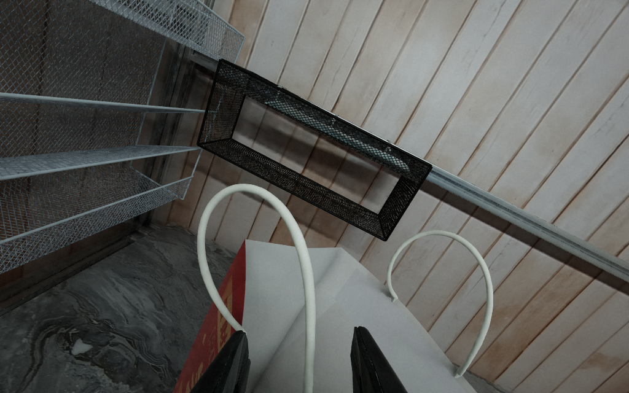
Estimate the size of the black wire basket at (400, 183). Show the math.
Physical size: about 34.4 cm
Edge pixels: (208, 100), (410, 203)
Apparent size = sqrt((410 - 208)^2 + (203 - 100)^2) = 227 px
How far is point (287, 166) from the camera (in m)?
0.538
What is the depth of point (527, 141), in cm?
47.4
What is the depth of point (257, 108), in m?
0.510
